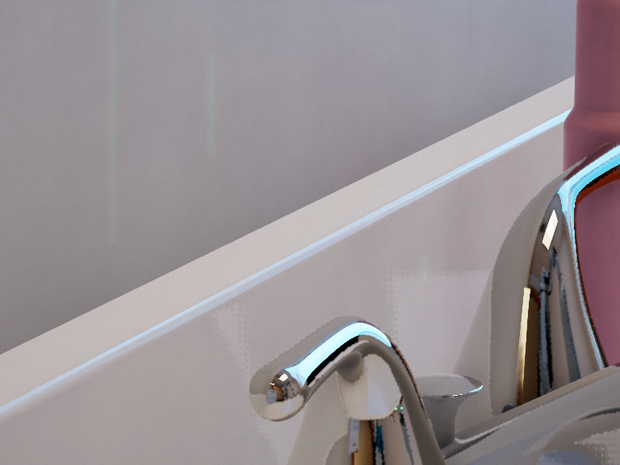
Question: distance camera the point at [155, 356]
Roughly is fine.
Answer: 51 centimetres.

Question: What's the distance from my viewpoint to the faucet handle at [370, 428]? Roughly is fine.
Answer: 48 centimetres.

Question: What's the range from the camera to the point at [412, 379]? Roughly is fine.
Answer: 48 centimetres.

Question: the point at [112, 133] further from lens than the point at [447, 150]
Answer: No.

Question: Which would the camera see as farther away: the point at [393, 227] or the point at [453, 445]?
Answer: The point at [393, 227].

